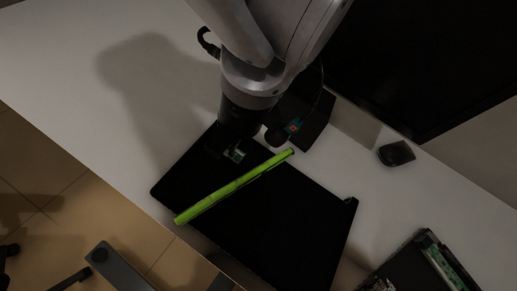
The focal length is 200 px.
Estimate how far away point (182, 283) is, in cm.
95.2
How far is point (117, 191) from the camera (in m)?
1.06
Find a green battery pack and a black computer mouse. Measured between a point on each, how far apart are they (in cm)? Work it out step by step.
Green battery pack: pixel (225, 189), depth: about 34.7 cm
Black computer mouse: pixel (389, 152), depth: about 46.9 cm
Gap across the image: about 38.5 cm
Depth gap = 46.9 - 34.7 = 12.2 cm
Total distance = sqrt(gap across the image^2 + depth gap^2) = sqrt(38.5^2 + 12.2^2) = 40.4 cm
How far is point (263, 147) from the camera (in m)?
0.43
